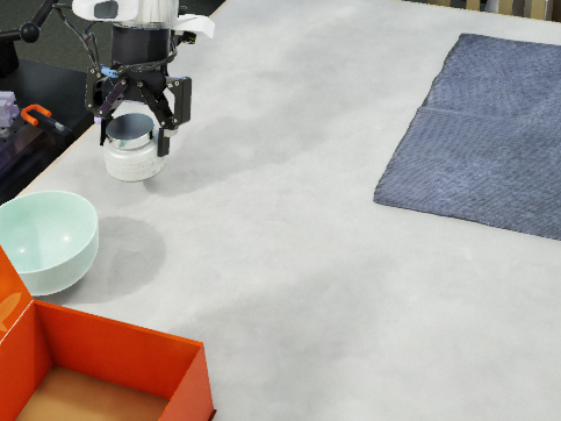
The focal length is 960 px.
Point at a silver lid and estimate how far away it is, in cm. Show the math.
Position in the image: (136, 128)
Edge pixels: (107, 135), (154, 125)
Size in the image = sqrt((154 - 107)**2 + (135 - 125)**2) = 48 px
Physical size ~ 6.2 cm
Depth = focal length * physical size / size in the image = 960 * 6.2 / 48 = 124.0 cm
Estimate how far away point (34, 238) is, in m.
1.222
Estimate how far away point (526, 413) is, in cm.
92.3
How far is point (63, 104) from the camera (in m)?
1.550
